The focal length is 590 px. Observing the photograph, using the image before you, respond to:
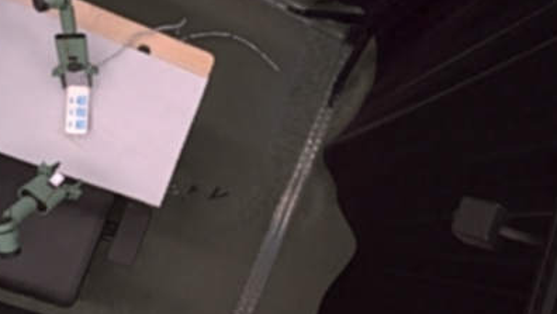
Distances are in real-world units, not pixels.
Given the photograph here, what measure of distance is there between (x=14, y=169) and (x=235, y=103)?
3.431ft

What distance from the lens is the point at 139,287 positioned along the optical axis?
104.03 inches

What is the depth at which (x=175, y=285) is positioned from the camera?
2.68 metres

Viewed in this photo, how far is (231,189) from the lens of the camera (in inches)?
109.33

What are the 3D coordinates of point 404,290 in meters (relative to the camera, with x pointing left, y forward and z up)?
(-0.457, 2.125, -0.482)

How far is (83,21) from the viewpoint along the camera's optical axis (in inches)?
82.70

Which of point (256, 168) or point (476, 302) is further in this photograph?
point (256, 168)

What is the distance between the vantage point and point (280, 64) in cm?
289.6

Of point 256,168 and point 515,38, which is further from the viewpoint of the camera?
point 256,168

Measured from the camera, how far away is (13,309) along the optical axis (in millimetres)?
1994

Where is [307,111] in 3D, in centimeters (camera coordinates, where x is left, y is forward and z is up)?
(-14.5, 290.0, 22.4)

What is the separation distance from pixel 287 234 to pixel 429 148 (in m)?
1.15

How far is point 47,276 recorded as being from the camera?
2.16 metres

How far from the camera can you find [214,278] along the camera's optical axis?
106.97 inches

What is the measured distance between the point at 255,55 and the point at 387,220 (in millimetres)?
1063

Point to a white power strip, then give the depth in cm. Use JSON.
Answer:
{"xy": [78, 102], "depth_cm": 202.1}

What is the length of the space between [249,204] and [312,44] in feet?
2.85

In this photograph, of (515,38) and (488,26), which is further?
(488,26)
